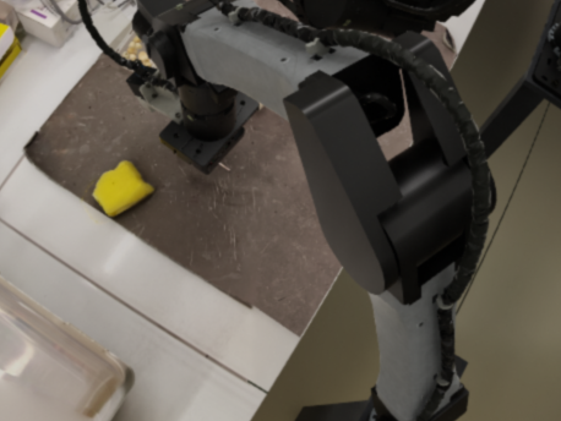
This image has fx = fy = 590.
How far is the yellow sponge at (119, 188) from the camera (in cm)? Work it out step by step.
Real span ~ 6.1 cm
Edge pixels: (100, 203), (140, 174)
Span in pixels = sqrt((140 - 100)**2 + (203 - 174)**2) = 49 px
Distance from the camera = focal length * real span / span in pixels = 590 * 6.1 / 49 = 73.4 cm
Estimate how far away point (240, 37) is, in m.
0.381
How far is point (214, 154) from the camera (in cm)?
61.7
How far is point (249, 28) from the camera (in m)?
0.382
